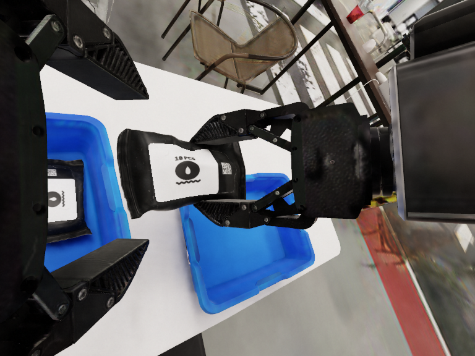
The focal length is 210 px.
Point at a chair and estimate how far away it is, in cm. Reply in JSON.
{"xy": [235, 55], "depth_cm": 112.0}
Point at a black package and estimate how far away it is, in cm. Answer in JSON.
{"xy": [174, 171], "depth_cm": 20.1}
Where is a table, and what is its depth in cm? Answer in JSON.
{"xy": [360, 63], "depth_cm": 119.6}
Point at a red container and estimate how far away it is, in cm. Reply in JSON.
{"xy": [359, 8], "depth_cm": 134.5}
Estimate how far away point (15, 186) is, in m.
0.059
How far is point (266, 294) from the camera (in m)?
0.497
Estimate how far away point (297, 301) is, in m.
1.518
